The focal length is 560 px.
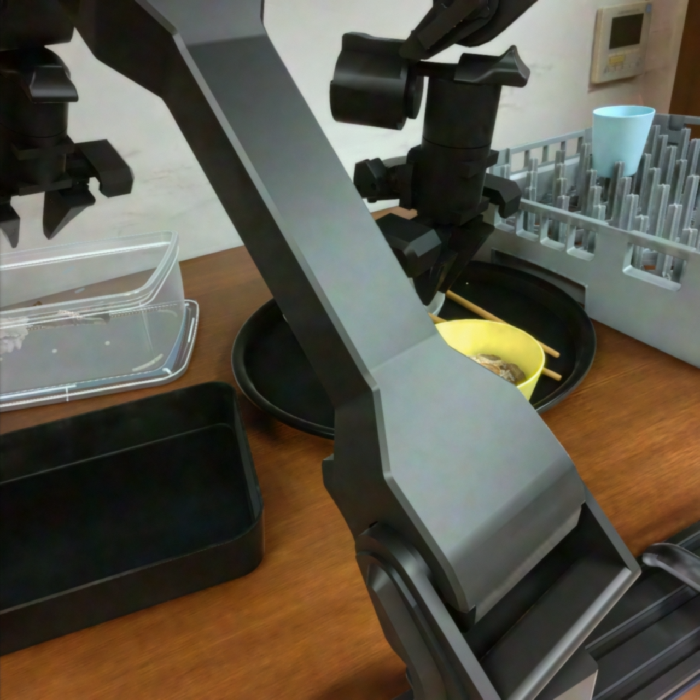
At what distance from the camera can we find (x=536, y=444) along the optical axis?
20.2cm

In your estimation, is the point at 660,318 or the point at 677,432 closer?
the point at 677,432

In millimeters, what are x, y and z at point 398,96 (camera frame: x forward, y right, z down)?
(430, 38, -194)

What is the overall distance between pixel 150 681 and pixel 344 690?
110mm

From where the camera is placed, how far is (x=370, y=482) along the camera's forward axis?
0.188 meters

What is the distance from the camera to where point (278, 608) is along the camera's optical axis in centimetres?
34.5

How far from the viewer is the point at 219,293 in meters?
0.759

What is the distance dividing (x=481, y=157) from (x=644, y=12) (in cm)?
88.0

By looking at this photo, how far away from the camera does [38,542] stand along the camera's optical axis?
1.340 ft

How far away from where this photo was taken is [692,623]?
11.44 inches

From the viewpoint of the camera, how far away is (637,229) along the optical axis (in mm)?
585

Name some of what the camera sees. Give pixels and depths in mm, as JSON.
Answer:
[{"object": "clear plastic bin", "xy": [131, 299], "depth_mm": 522}, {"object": "blue cup", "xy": [617, 131], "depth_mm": 742}, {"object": "black rectangular bin", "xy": [77, 489], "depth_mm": 452}]

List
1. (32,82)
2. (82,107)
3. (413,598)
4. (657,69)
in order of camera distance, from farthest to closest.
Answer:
(657,69), (82,107), (32,82), (413,598)

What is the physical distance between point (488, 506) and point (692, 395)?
381 mm

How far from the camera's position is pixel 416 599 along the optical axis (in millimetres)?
179

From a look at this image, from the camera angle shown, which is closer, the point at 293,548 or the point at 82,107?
the point at 293,548

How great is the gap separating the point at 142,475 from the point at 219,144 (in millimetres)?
332

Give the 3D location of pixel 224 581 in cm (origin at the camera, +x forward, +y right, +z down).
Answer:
(36.2, -8.1, 14.9)
